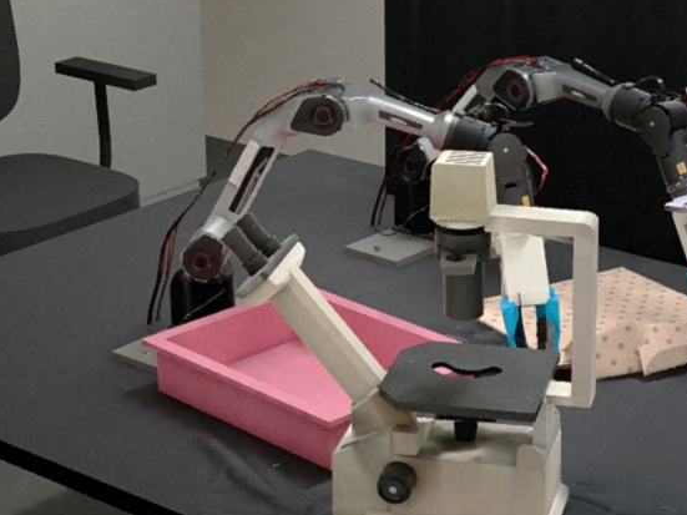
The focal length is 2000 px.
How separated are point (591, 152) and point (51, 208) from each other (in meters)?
1.457

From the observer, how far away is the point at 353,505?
2360 millimetres

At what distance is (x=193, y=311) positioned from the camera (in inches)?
112.92

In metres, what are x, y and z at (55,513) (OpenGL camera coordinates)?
(-0.576, -0.511, -3.992)

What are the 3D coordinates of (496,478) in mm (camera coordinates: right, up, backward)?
(176, -253, -2296)

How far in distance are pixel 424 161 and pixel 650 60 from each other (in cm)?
39.2

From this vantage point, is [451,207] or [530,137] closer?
[451,207]

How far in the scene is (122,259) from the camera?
3.252 m

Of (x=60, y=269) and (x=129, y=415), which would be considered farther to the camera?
(x=60, y=269)

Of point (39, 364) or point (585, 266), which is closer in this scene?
point (585, 266)

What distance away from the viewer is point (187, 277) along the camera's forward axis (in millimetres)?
2878

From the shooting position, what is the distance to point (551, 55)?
322.6cm

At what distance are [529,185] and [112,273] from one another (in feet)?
2.552

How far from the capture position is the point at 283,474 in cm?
251.6

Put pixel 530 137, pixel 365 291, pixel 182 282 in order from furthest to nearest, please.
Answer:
pixel 530 137
pixel 365 291
pixel 182 282

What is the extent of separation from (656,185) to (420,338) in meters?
0.626

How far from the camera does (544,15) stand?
3217mm

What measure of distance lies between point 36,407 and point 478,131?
71.0 centimetres

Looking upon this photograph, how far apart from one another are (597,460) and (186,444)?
1.742ft

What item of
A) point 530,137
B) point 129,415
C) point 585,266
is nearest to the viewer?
point 585,266

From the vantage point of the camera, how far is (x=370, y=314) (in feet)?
9.212

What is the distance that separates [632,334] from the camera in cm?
277.5

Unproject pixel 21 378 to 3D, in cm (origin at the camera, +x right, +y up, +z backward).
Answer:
(-45.3, -17.0, -280.8)
